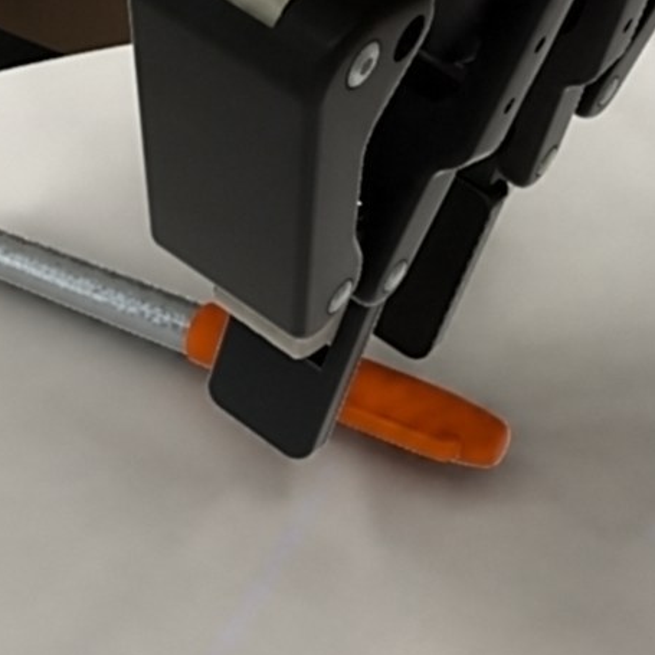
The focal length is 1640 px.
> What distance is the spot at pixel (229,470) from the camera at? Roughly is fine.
11 inches
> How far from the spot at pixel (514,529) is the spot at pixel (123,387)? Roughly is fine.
3 inches
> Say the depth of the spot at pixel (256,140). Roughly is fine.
7 inches
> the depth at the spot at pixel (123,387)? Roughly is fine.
12 inches
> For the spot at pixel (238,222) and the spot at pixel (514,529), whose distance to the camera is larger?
the spot at pixel (514,529)
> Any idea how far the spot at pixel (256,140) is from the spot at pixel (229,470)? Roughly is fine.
4 inches
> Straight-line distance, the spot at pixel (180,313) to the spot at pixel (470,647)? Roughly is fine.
4 inches
